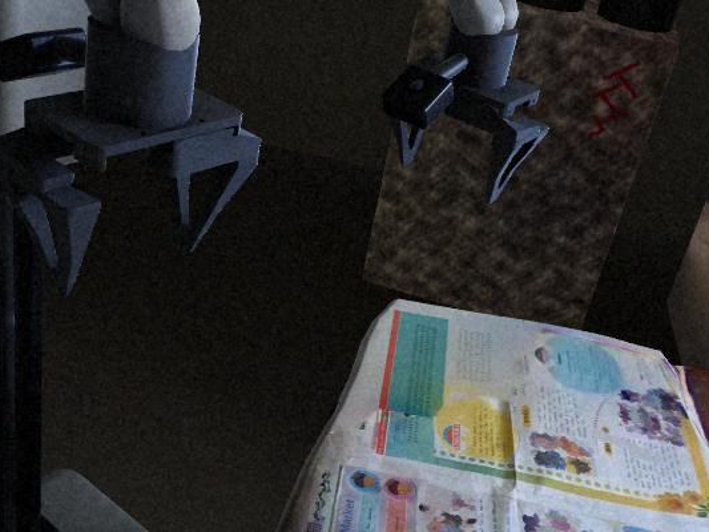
Q: If I'm looking through this camera, how far away is the surface at (156, 7)?
A: 43.5 cm
Q: Can you tell how far the surface at (427, 88) is from the camera?
A: 72.3 cm
Q: How much is the distance from the surface at (17, 41) to the surface at (12, 350)?
A: 60.6 cm
Q: What is the distance between the surface at (156, 7) and the surface at (23, 129), measured point to point?
A: 10.5 cm
Q: How far is the surface at (12, 350) from where the picture was taken?
A: 104.4 cm
Q: For the log: distance between the surface at (128, 524) and the surface at (644, 29)?
A: 156.8 cm
